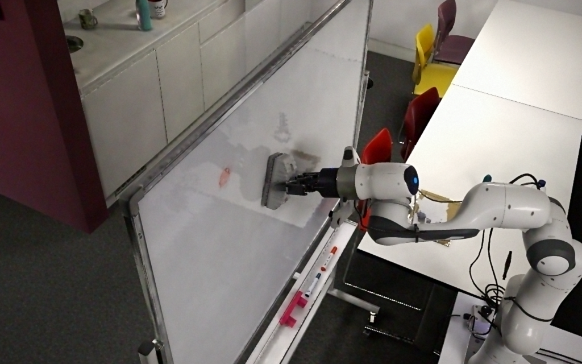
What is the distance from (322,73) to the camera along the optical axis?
60.78 inches

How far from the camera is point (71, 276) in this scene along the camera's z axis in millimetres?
2932

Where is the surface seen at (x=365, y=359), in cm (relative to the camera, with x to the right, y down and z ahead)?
(36.2, 86.5, 263.8)

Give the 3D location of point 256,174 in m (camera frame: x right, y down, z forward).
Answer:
(-0.087, -0.018, 1.337)

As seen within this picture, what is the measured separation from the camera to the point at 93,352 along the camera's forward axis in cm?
260.0

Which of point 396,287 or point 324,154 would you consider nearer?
point 324,154

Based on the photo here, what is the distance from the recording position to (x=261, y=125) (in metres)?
1.27

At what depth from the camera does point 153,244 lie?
39.47 inches

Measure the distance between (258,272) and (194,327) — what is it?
0.33 m

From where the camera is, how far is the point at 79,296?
2.84 metres

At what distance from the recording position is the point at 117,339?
265.6cm

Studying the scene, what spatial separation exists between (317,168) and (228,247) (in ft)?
1.86

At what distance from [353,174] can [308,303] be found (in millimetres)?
939

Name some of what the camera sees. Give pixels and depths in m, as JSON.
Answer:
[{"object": "pink-red holder", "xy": [293, 303], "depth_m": 1.995}, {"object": "grey whiteboard eraser", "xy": [283, 170], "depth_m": 1.352}]

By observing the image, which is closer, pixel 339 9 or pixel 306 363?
pixel 339 9

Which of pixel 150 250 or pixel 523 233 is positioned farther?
pixel 523 233

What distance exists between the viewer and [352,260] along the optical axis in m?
3.11

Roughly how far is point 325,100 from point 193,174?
70.3cm
